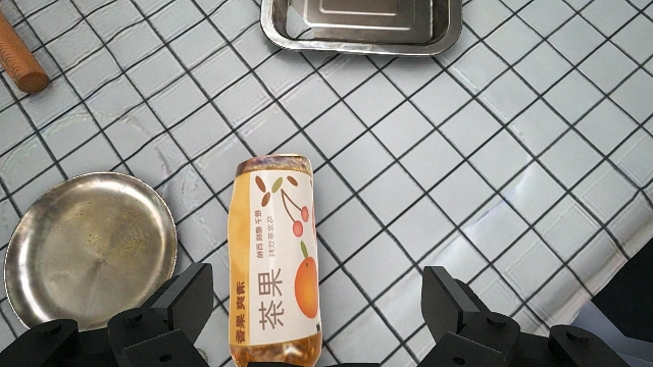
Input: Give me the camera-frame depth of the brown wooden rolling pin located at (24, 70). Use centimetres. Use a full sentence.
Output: Seen from the camera, the brown wooden rolling pin located at (24, 70) lies at a depth of 30.7 centimetres.
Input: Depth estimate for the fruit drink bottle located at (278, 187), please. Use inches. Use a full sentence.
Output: Seen from the camera, the fruit drink bottle located at (278, 187) lies at a depth of 9.5 inches.
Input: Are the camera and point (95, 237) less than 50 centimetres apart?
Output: Yes
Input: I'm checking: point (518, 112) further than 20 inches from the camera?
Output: No
